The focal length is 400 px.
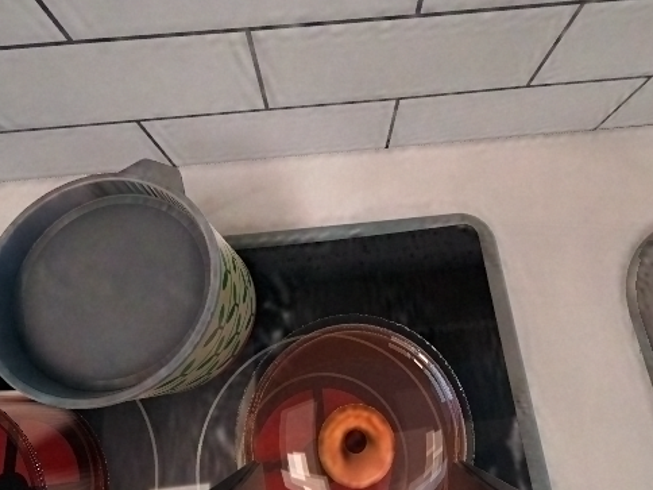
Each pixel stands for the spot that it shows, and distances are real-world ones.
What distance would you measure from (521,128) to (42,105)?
0.19 m

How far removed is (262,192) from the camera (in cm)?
18.1

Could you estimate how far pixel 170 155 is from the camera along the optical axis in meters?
0.18

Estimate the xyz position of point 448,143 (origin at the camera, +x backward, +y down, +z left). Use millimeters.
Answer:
(-186, -48, -58)

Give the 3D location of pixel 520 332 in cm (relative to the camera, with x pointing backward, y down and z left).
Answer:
(-15.9, 3.6, -8.0)

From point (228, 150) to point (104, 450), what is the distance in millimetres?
127

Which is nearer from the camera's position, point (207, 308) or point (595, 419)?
point (207, 308)

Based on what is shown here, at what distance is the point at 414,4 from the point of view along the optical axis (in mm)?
113

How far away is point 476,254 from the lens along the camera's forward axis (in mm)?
165

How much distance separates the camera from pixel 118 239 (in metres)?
0.12

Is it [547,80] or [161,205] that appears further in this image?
[547,80]

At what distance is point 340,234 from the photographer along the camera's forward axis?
170mm

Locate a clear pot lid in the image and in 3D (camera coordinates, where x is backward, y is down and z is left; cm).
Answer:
(379, 483), at (-12.7, 7.8, -1.8)

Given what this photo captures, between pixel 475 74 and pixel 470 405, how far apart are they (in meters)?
0.12

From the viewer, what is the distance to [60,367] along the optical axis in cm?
11.2

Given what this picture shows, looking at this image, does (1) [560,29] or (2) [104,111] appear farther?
(2) [104,111]

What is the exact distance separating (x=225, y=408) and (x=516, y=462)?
0.11 m

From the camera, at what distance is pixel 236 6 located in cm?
10.9
